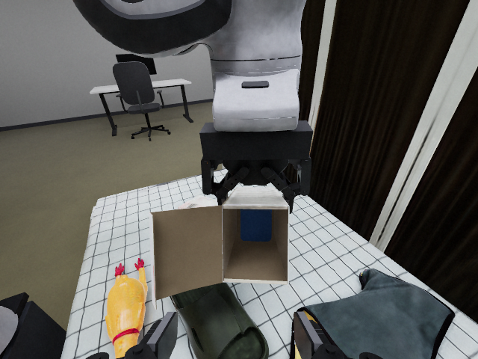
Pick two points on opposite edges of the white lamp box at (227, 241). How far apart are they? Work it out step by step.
True size ≈ 17.1 cm
Endpoints: (151, 256), (289, 230)
Size in pixels = √((289 - 151)² + (256 - 230)²) = 140 px
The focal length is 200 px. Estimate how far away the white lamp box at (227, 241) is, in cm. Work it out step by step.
Depth = focal length · true size / size in pixels = 200 · 17.1 / 140 = 24.4 cm
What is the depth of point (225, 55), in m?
0.169
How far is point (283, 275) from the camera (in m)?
0.270
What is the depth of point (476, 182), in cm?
53.7
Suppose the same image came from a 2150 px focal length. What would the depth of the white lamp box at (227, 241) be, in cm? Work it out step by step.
Depth = focal length · true size / size in pixels = 2150 · 17.1 / 140 = 262.6 cm
